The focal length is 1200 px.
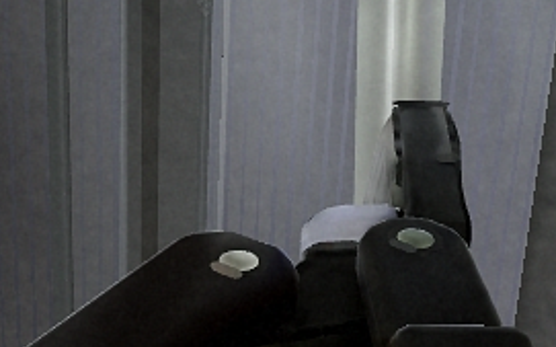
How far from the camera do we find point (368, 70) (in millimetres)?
200

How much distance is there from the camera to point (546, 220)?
0.746ft

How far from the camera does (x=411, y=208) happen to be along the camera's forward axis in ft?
0.452

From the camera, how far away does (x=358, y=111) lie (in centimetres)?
20.6

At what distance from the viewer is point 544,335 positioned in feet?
0.780

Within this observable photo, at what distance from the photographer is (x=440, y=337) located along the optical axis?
3.99 inches

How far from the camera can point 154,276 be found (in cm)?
11.7

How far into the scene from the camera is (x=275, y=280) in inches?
4.63
